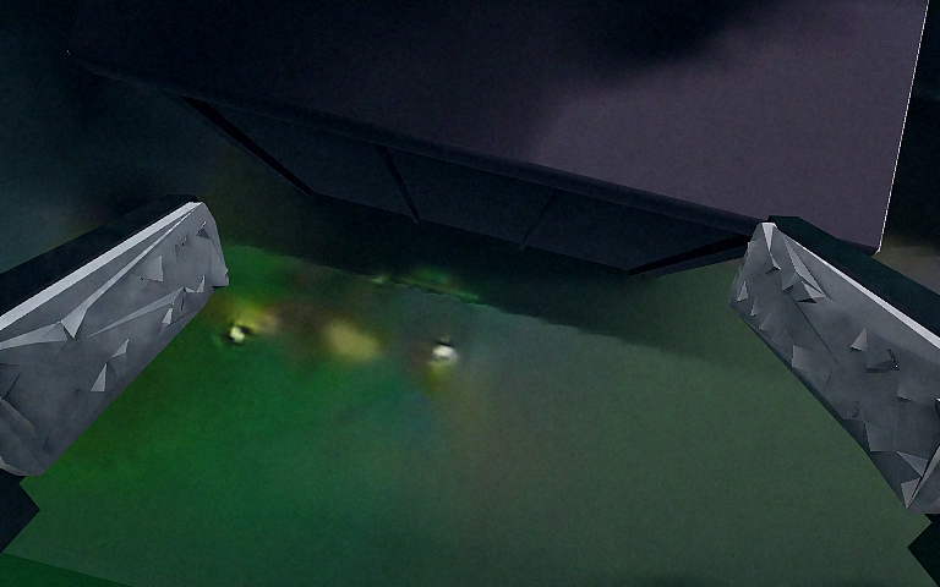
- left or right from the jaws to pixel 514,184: Right.
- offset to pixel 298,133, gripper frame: Left 0.17m, then down 0.05m, then forward 0.35m.
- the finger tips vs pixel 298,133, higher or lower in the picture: Lower.
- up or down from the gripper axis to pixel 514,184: Down.
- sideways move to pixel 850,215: Right 0.26m.
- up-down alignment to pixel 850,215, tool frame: Down 0.08m.
